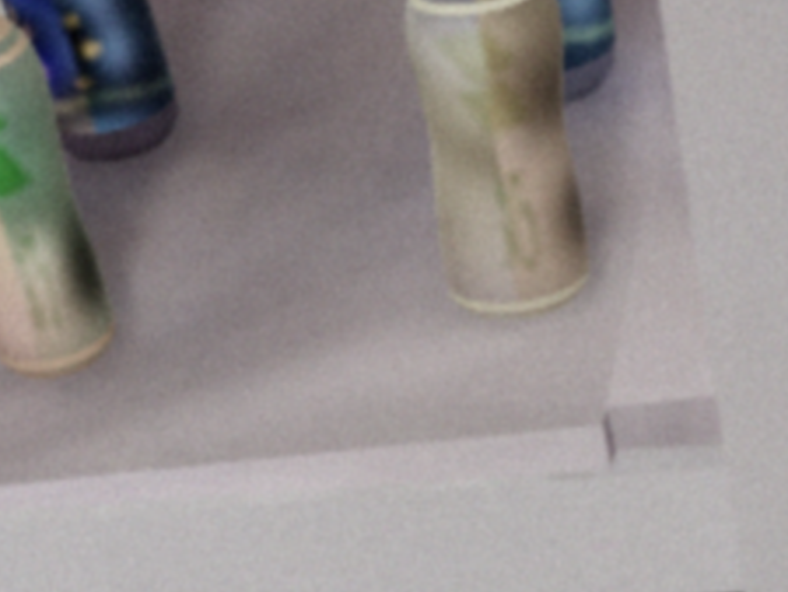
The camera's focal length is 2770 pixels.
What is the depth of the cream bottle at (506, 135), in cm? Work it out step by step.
Real size ≈ 5.4 cm
Opposite edges: (431, 148), (566, 126)
Size in the image = √((566 − 431)² + (148 − 126)²) = 137 px
Distance = focal length × real size ÷ size in the image = 2770 × 5.4 ÷ 137 = 109.2 cm
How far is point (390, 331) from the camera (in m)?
1.128
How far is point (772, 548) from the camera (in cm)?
104.0
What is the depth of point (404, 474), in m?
1.055
